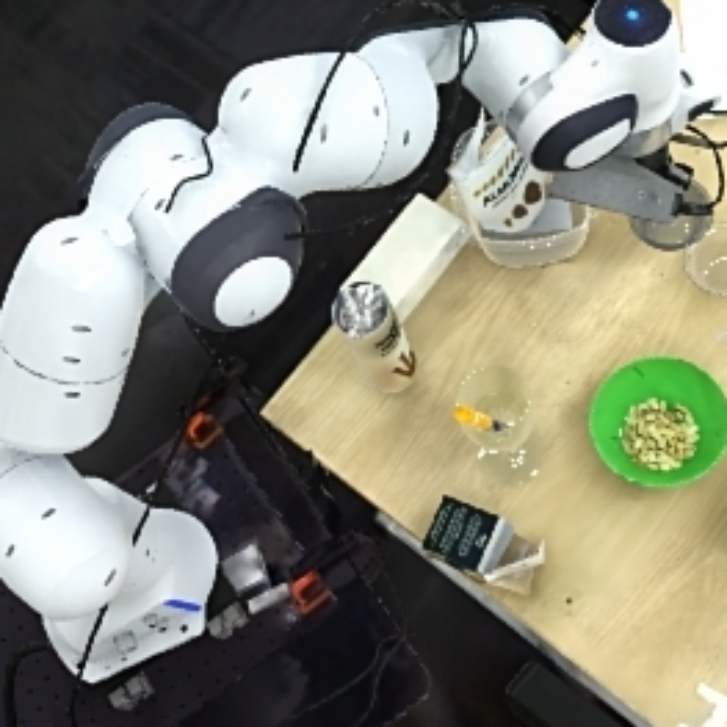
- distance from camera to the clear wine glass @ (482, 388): 1298 mm
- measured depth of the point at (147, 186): 894 mm
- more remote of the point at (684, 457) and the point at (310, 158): the point at (684, 457)
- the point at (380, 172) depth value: 951 mm
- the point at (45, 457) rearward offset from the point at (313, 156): 141 mm
